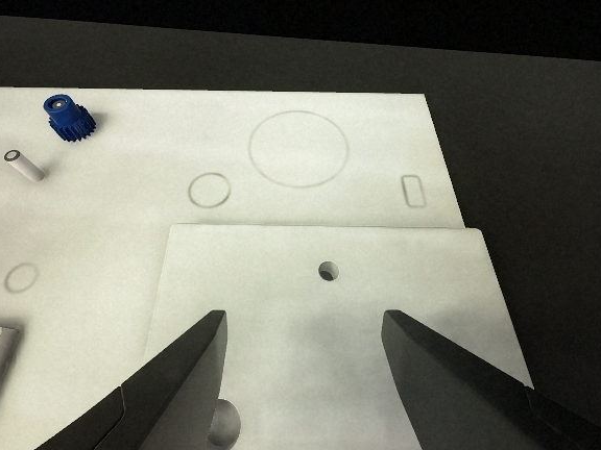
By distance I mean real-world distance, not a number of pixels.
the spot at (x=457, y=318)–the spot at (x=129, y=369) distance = 0.140 metres
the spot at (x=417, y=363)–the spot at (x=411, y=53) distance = 0.251 metres
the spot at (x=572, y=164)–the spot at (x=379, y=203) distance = 0.134 metres
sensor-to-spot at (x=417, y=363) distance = 0.068 metres
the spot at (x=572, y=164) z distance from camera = 0.199 metres
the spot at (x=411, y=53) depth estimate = 0.242 metres
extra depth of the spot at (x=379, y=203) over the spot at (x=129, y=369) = 0.048 metres
